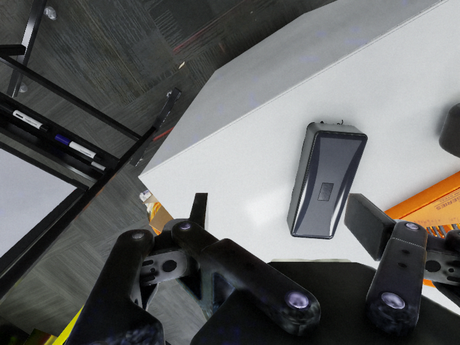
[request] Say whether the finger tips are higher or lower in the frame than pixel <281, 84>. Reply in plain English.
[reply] In the frame, the finger tips appear lower than pixel <281, 84>.
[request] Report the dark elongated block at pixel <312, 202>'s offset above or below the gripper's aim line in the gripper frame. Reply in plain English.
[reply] The up/down move of the end effector in its own frame that lines it up with the dark elongated block at pixel <312, 202> is 42 mm down.
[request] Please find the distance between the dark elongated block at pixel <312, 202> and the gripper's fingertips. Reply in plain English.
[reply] Right now, the dark elongated block is 105 mm from the gripper tips.
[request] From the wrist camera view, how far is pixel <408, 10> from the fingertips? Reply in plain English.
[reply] Pixel <408, 10> lies roughly 216 mm from the fingertips.
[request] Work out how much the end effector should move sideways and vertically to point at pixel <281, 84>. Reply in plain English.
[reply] Aiming the tool tip at pixel <281, 84> without moving forward requires 26 mm right and 70 mm up.
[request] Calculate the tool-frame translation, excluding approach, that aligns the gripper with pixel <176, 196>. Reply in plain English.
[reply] The sideways and vertical offset from the gripper's axis to pixel <176, 196> is 88 mm left and 51 mm down.
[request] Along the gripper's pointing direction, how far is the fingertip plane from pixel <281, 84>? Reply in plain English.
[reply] Along the gripper's pointing direction, pixel <281, 84> lies ahead of the fingertips by 127 mm.
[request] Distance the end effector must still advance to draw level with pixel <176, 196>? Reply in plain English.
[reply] The fingertips would draw level with pixel <176, 196> after a forward move of 114 mm.
